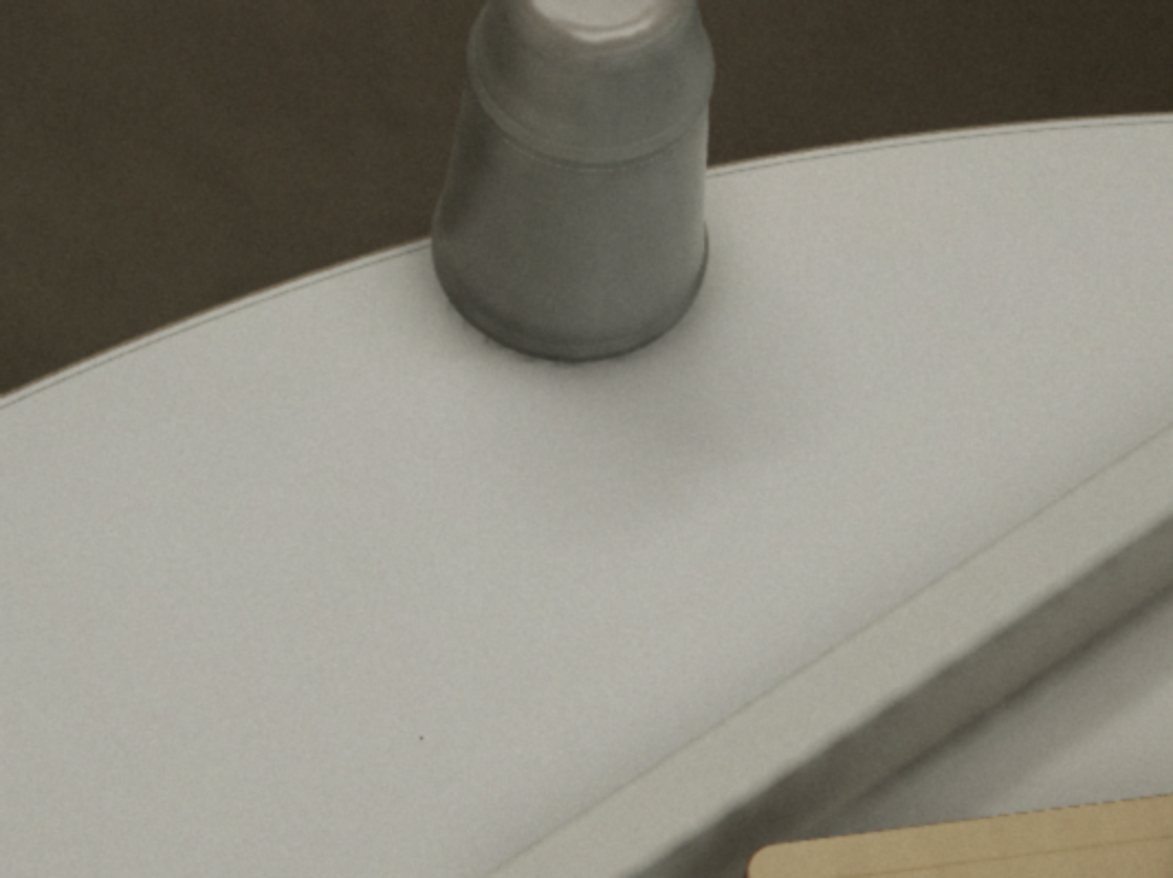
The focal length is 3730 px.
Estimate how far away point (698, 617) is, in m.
0.578
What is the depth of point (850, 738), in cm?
53.8
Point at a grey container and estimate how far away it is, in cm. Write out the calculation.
Position in the image: (551, 232)
Edges: (447, 175), (706, 184)
Size in the image = √((706 - 447)² + (184 - 175)²) = 259 px
Actual size ≈ 4.1 cm
Depth = focal length × actual size / size in the image = 3730 × 4.1 / 259 = 59.0 cm
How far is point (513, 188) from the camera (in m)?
0.570
